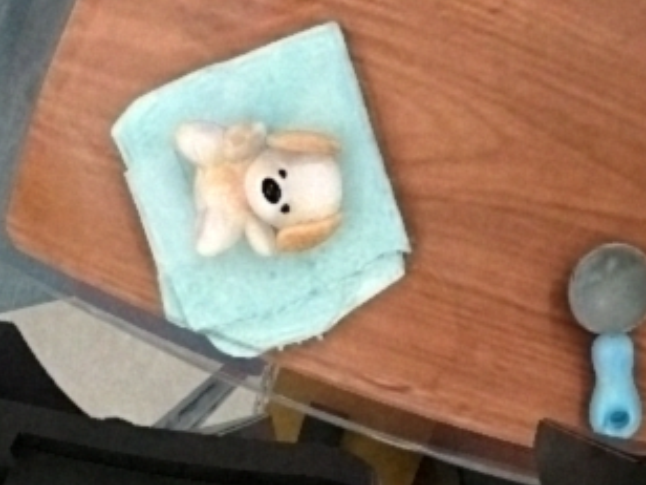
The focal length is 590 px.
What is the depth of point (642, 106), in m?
0.237
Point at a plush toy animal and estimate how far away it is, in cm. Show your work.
Location: (298, 166)
Endpoints: (193, 187), (341, 187)
Apparent span = 341 - 193 = 148 px
True span ≈ 5.7 cm
Depth = focal length * true span / apparent span = 590 * 5.7 / 148 = 22.7 cm
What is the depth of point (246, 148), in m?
0.210
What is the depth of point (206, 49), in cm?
24.3
